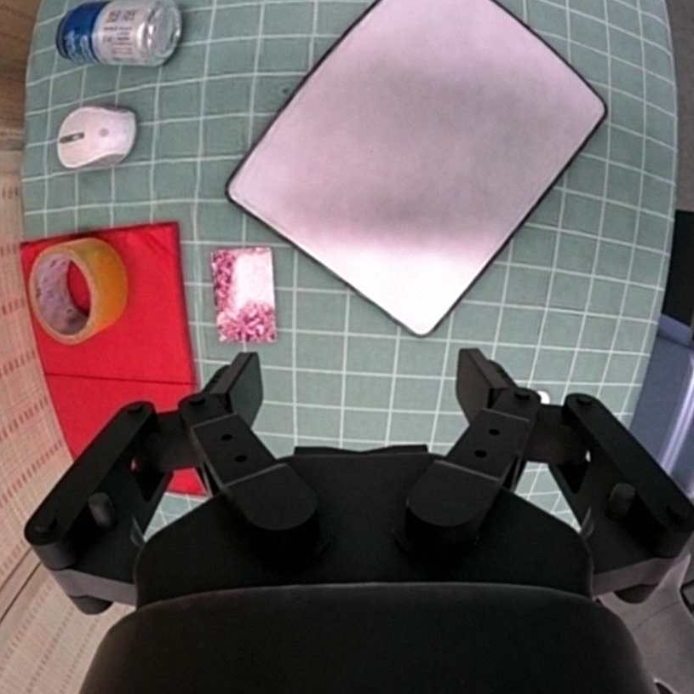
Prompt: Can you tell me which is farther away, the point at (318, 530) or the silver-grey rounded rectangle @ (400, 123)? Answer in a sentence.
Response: The silver-grey rounded rectangle @ (400, 123) is further away.

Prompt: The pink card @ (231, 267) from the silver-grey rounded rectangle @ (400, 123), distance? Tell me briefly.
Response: Close to 0.192 m.

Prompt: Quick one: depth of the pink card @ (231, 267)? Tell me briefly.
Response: 0.330 m.

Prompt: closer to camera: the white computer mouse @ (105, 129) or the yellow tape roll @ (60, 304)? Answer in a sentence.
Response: It's the white computer mouse.

